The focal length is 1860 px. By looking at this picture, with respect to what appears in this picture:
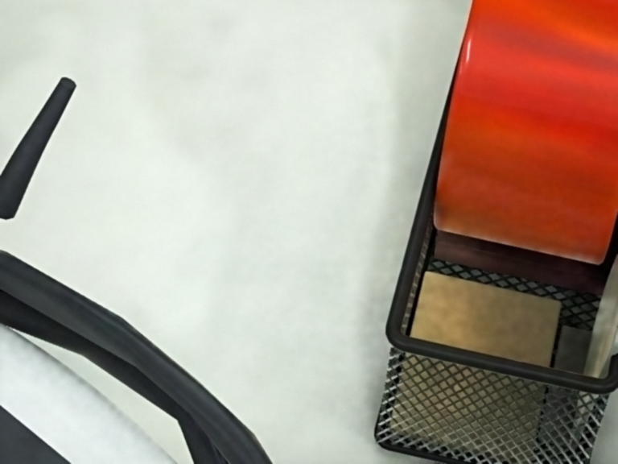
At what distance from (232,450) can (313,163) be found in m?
0.337

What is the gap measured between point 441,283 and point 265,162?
0.071 metres

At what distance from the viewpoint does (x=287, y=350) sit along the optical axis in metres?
0.537

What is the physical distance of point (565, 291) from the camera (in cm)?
55.1

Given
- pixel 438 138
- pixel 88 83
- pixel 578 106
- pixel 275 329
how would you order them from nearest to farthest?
pixel 578 106
pixel 438 138
pixel 275 329
pixel 88 83

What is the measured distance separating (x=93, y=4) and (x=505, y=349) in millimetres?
185

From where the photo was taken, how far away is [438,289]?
543mm

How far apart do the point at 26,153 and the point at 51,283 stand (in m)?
0.024

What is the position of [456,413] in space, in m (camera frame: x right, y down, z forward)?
(0.041, 0.051, 0.520)

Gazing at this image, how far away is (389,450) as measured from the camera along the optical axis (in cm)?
51.8

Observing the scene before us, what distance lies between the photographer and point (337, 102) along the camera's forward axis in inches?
23.21

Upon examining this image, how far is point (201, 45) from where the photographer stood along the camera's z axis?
602 millimetres

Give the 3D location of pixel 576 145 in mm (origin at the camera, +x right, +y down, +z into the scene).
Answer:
(68, -22, 472)

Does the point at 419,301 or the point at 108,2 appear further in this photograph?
the point at 108,2

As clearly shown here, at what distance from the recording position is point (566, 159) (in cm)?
47.5

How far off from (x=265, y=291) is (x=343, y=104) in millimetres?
75

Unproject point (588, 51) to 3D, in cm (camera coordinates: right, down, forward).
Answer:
(7.0, -4.5, 46.7)

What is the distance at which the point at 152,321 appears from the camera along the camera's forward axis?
54.1 cm

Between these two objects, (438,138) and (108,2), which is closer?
(438,138)

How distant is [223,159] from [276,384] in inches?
3.24

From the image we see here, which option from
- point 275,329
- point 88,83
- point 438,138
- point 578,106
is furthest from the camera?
point 88,83

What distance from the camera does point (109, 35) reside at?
60.4 cm

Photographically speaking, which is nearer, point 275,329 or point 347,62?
point 275,329
